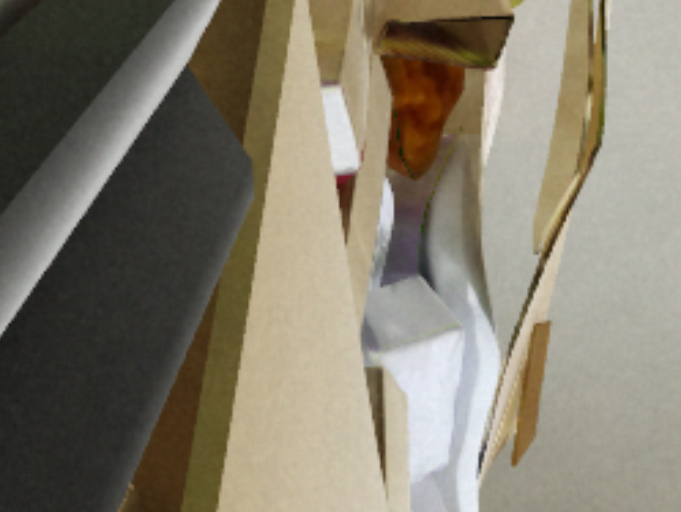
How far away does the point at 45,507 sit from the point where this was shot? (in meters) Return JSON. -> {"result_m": 0.069}
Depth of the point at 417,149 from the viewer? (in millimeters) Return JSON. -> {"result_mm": 744}
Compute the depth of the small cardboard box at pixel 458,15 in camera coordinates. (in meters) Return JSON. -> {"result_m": 0.569}
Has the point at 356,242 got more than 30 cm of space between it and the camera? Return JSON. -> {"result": true}
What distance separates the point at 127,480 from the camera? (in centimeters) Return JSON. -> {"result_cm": 7.9}
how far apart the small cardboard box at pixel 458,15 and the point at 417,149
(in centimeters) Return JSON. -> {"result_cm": 17.9}
